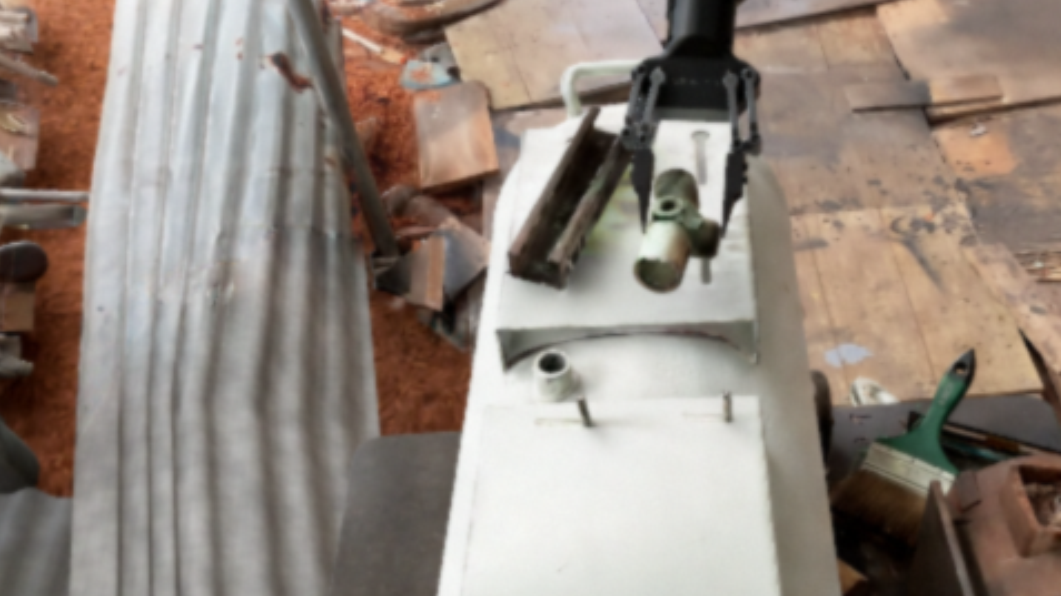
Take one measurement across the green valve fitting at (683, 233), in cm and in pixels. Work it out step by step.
Actual span ≈ 5.3 cm
Endpoints: (647, 225), (720, 243)
Span in the image = √((720 - 647)² + (243 - 225)²) = 75 px
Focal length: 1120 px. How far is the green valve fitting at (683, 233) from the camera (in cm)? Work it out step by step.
Distance = focal length · actual span / span in the image = 1120 · 5.3 / 75 = 79.1 cm
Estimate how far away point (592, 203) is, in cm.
85.4
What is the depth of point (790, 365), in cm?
86.6
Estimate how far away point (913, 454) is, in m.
1.134
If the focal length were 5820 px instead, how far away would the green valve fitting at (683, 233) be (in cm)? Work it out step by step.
Distance = focal length · actual span / span in the image = 5820 · 5.3 / 75 = 411.3 cm
